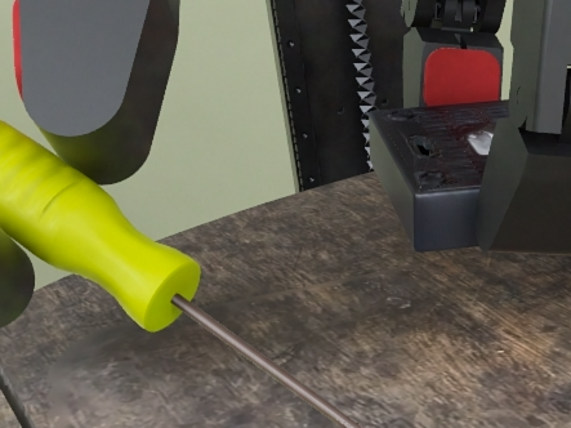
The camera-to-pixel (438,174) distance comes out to 45 cm.
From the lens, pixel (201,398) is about 47 cm away.
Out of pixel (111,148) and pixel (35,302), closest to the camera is pixel (111,148).
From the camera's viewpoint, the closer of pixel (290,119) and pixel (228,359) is pixel (228,359).
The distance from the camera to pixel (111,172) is 32 cm.
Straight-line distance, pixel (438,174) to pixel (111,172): 17 cm.
